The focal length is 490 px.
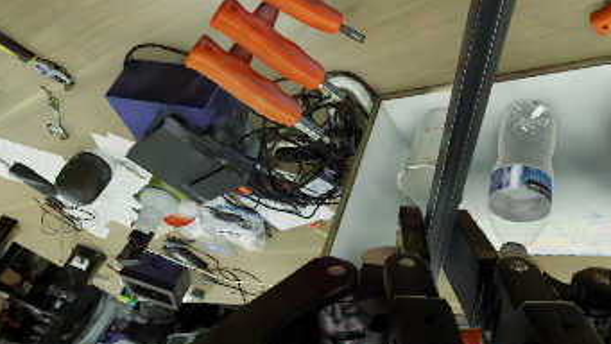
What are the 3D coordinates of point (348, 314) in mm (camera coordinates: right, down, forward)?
(11, 35, 119)

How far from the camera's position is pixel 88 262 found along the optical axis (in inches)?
66.83

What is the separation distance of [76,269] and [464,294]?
1.801m

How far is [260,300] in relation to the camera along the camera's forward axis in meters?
0.108

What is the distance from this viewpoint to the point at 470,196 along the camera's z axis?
759 millimetres

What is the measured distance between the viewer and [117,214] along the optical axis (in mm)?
1390

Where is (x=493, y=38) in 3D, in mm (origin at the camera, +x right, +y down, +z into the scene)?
(41, -29, 104)

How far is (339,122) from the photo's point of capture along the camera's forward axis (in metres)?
0.716

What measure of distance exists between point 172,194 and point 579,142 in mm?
652

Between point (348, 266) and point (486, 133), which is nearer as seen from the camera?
point (348, 266)

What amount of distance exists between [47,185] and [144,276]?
380 mm

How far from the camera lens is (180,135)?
70.5cm

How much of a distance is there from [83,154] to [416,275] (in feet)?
3.637

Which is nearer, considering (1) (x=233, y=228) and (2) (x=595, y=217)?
(2) (x=595, y=217)

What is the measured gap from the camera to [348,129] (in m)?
0.721

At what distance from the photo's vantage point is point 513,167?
0.510 meters

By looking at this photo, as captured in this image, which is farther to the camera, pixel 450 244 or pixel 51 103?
pixel 51 103
